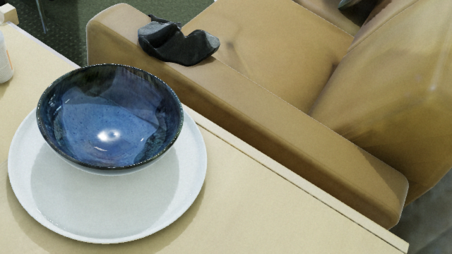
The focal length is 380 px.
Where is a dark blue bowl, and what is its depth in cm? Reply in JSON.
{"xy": [81, 125], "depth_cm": 54.8}
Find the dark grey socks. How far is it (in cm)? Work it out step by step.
Position in the image: (183, 51)
Edge pixels: (137, 30), (211, 55)
Size in pixels = sqrt((211 - 137)^2 + (55 - 30)^2) = 78 px
Real size ≈ 14.9 cm
Distance from the camera = focal length * real size / size in pixels = 380 * 14.9 / 78 = 72.6 cm
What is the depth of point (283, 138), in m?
0.705
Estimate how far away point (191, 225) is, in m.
0.522
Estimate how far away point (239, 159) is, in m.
0.604
